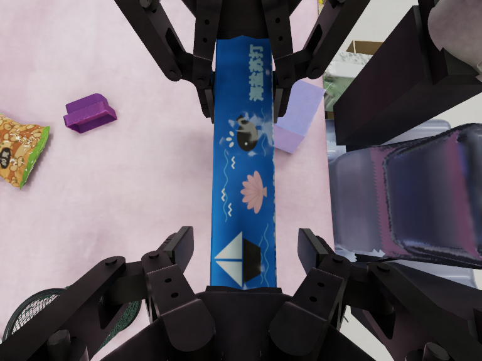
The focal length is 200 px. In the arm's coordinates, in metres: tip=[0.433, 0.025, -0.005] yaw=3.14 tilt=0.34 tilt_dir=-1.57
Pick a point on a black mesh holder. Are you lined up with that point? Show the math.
Black mesh holder: at (17, 313)
Going straight down, the gripper lands at: (245, 233)
Offset right in the image ~ -0.222 m
Offset up in the image ~ -0.080 m
Image right, in the arm's axes = (cos(yaw), sin(yaw)) = (cos(3.14), sin(3.14)) = (-1.000, 0.002)
Image up, in the arm's axes = (-sin(yaw), cos(yaw)) = (-0.002, -1.000)
Move = offset right * image right + offset up * image up = -0.222 * (-1.000, 0.002) + (-0.080) * (-0.002, -1.000) = (0.222, 0.080) m
Goal = tip + move = (0.433, 0.025) + (0.222, 0.080) = (0.655, 0.105) m
Length of the move = sqrt(0.222**2 + 0.080**2) = 0.236 m
Lined up (within 0.02 m)? 0.236 >= 0.02, so no
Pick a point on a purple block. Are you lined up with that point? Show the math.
Purple block: at (93, 111)
Going straight down, the gripper lands at: (245, 233)
Offset right in the image ~ -0.232 m
Offset up in the image ~ 0.168 m
Image right, in the arm's axes = (cos(yaw), sin(yaw)) = (cos(3.14), sin(3.14)) = (-1.000, 0.002)
Image up, in the arm's axes = (-sin(yaw), cos(yaw)) = (-0.002, -1.000)
Move = offset right * image right + offset up * image up = -0.232 * (-1.000, 0.002) + 0.168 * (-0.002, -1.000) = (0.232, -0.168) m
Goal = tip + move = (0.433, 0.025) + (0.232, -0.168) = (0.665, -0.143) m
Length of the move = sqrt(0.232**2 + (-0.168)**2) = 0.286 m
Lined up (within 0.02 m)? 0.286 >= 0.02, so no
